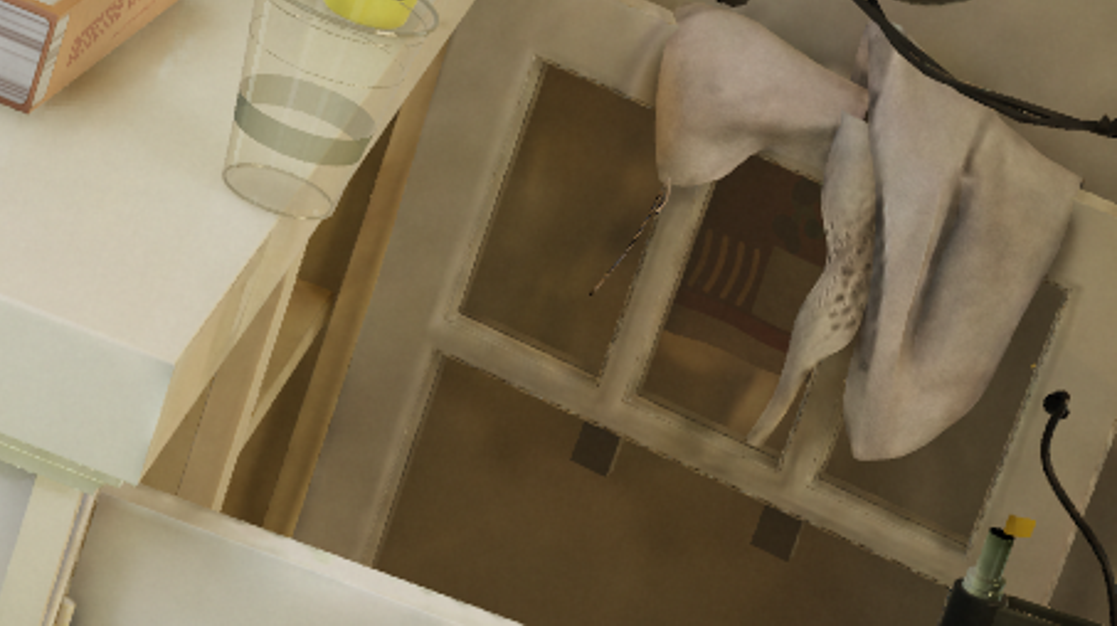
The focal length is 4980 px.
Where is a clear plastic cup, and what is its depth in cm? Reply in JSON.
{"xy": [348, 38], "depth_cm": 226.8}
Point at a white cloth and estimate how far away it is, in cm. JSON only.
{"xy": [953, 257], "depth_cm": 304.3}
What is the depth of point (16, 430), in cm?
214.8
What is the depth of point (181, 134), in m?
2.372
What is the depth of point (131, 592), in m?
2.246
